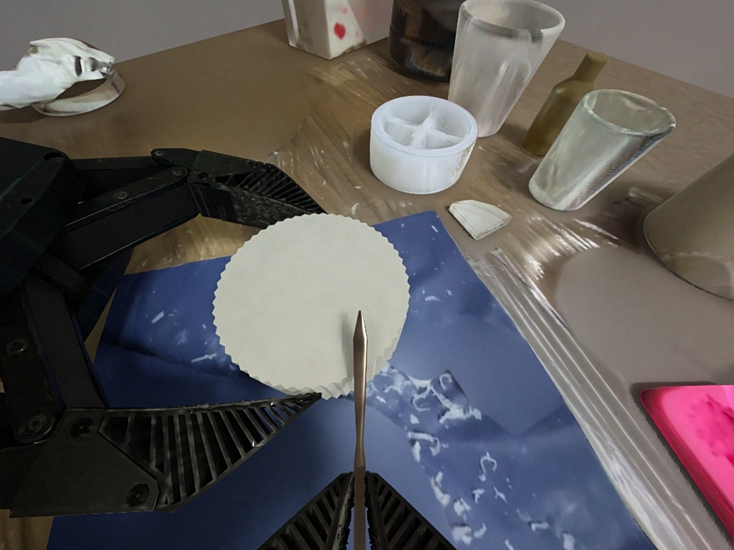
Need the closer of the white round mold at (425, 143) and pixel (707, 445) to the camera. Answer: pixel (707, 445)
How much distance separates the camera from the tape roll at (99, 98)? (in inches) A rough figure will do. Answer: 11
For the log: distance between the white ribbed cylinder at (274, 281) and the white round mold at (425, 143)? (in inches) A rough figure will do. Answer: 7
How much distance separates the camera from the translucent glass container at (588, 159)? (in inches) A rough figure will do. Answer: 7
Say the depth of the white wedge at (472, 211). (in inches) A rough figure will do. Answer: 8
